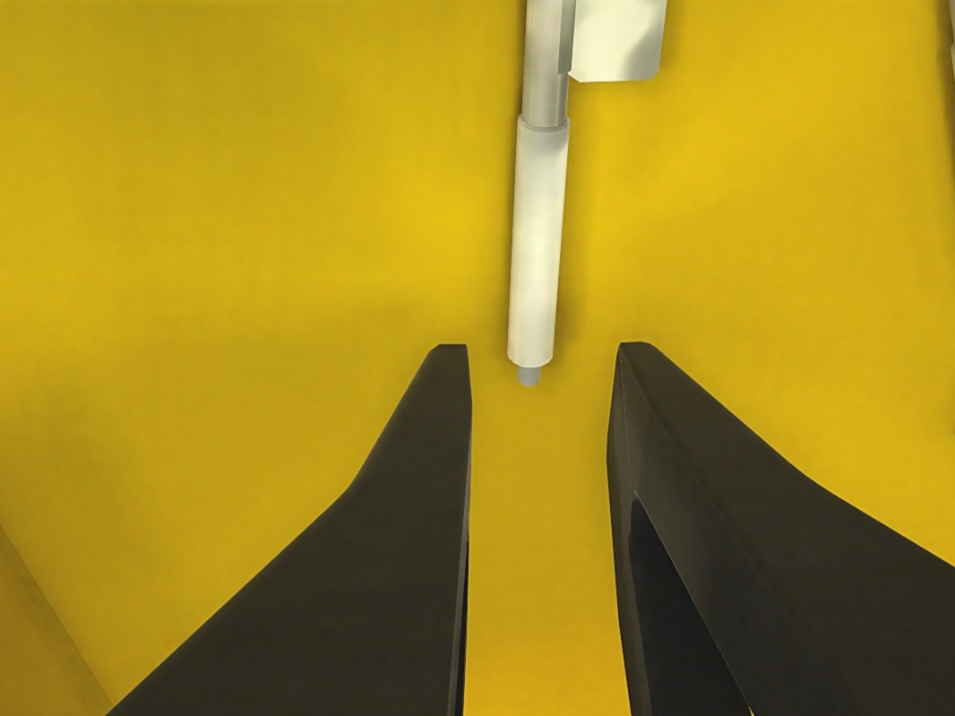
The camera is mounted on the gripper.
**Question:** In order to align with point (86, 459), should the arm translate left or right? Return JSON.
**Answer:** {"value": "left"}

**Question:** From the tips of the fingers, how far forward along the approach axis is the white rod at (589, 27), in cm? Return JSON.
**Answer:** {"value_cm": 1.5}

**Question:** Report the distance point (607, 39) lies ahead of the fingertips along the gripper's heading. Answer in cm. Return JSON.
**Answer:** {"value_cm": 1.6}

